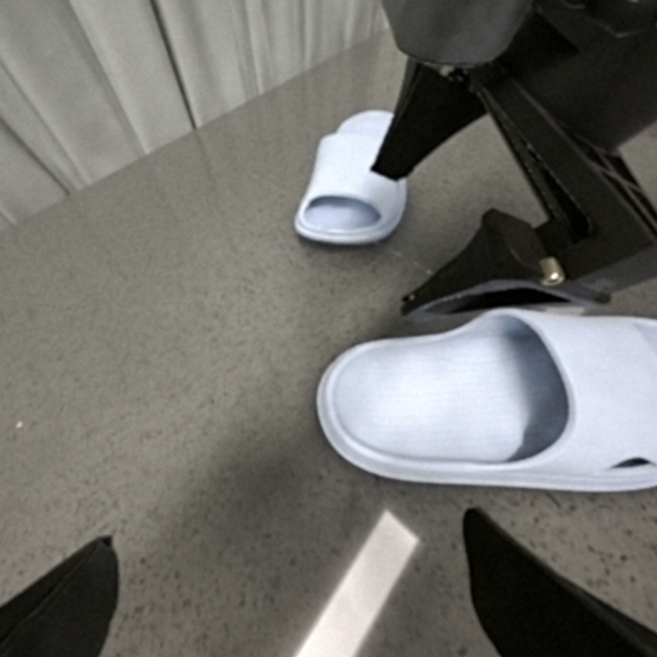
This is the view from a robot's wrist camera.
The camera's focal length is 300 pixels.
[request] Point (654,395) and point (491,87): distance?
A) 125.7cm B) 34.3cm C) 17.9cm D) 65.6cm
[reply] C)
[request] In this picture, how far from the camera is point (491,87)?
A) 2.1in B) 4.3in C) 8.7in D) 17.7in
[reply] B)
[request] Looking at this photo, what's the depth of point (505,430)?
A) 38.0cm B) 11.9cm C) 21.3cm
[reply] C)
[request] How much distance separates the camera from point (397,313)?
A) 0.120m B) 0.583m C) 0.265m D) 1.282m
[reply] C)
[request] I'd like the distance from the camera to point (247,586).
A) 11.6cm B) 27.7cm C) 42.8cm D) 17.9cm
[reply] D)
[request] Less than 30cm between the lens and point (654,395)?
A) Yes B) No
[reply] A)
